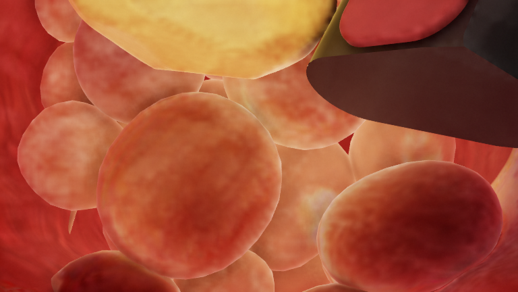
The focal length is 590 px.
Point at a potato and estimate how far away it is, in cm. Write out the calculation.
Pixel: (209, 201)
Edge pixels: (132, 261), (246, 109)
Apparent size = sqrt((246 - 132)^2 + (261 - 109)^2) = 190 px
True size ≈ 6.4 cm
Distance = focal length * true size / apparent size = 590 * 6.4 / 190 = 19.9 cm
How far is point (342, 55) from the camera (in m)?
0.12
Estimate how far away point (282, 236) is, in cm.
24.1
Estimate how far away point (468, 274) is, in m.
0.20
